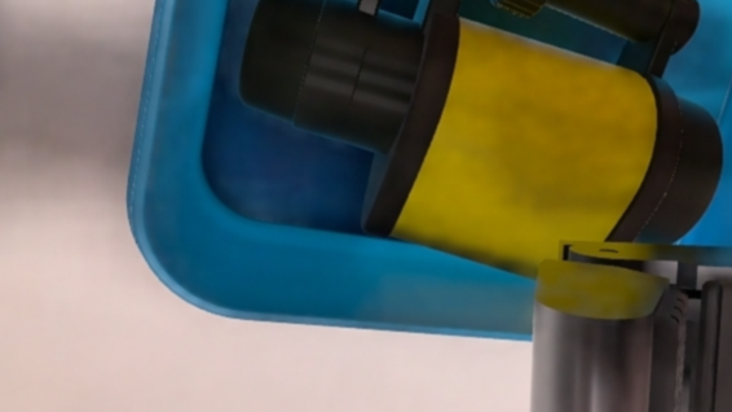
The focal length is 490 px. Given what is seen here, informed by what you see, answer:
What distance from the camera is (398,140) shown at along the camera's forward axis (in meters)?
0.11

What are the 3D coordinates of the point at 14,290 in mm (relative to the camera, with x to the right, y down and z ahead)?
(-90, 22, 154)

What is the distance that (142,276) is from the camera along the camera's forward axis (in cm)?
15.7

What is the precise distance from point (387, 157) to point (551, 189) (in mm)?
42

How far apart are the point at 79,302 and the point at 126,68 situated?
67 mm

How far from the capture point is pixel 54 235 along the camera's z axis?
5.96 inches

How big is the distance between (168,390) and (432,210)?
0.10 m

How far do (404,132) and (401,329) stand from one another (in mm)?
43

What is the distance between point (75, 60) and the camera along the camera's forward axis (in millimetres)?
141

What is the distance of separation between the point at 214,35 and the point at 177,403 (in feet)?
0.37

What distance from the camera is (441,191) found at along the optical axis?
11.8 cm

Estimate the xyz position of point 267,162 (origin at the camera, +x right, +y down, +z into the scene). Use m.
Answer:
(-0.026, -0.013, 0.150)

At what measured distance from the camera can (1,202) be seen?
148 millimetres

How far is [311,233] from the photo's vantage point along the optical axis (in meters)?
0.15

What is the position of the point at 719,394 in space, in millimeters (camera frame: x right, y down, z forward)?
(49, 26, 60)

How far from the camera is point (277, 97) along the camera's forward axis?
113 millimetres

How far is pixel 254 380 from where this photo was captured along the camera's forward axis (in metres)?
0.17
